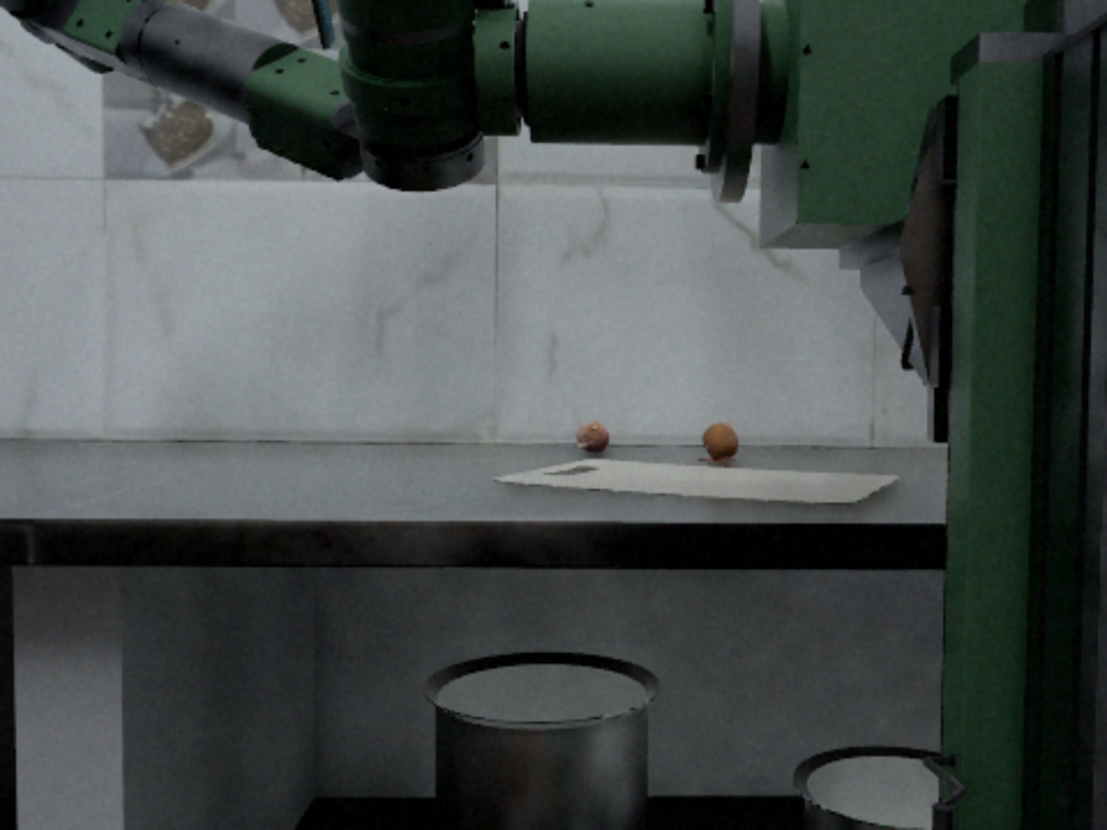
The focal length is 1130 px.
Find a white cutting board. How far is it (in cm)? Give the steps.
Pixel: (829, 487)
Edges: (528, 471), (876, 491)
Apparent size = √((876 − 528)² + (491 − 471)²) = 349 px
Real size ≈ 30.9 cm
Distance = focal length × real size / apparent size = 1130 × 30.9 / 349 = 100.0 cm
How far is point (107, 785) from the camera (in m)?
0.806
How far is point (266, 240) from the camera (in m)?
1.318
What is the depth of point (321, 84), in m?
0.784
